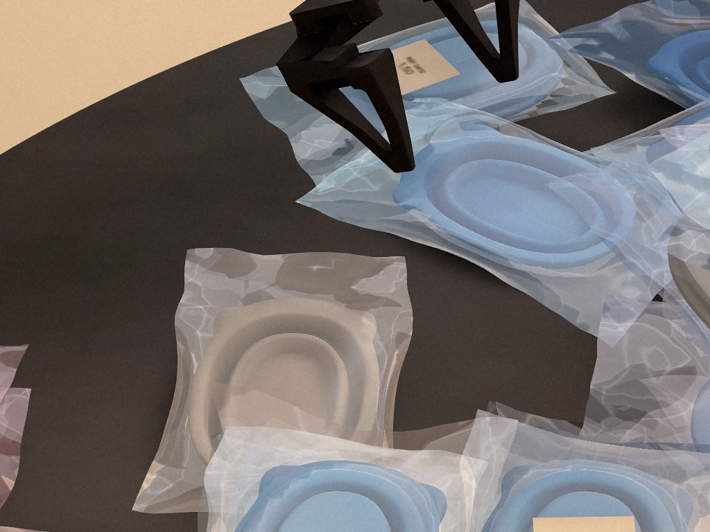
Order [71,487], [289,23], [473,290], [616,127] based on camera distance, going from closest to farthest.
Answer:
[71,487] < [473,290] < [616,127] < [289,23]

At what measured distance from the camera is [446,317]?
3.819 feet

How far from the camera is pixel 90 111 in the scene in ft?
4.333

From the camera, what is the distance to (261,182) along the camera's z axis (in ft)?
4.134

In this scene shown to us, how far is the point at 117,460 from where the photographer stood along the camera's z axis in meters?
1.092

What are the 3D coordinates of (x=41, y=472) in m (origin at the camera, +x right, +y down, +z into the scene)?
(-0.159, 0.105, 1.088)

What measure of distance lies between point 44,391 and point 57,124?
0.236 m

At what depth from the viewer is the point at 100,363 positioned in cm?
114.8

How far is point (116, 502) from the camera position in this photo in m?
1.070

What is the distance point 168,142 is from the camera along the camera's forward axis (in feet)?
4.243

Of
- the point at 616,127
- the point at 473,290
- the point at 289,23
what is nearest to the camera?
the point at 473,290

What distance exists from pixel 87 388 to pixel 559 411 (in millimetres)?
249

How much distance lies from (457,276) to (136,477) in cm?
22.3

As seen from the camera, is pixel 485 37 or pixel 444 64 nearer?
pixel 485 37

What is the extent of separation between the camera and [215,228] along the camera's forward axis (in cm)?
123.0

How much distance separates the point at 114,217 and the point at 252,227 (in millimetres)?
82

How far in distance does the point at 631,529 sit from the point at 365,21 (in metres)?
0.325

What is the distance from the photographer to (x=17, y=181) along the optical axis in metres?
1.270

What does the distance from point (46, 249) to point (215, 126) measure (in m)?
0.144

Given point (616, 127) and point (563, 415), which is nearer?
point (563, 415)

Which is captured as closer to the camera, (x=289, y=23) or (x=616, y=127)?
(x=616, y=127)

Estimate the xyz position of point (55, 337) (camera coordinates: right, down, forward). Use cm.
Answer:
(-16.3, 3.9, 116.5)

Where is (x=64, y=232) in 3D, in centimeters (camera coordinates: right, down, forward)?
(-16.7, -1.9, 123.3)
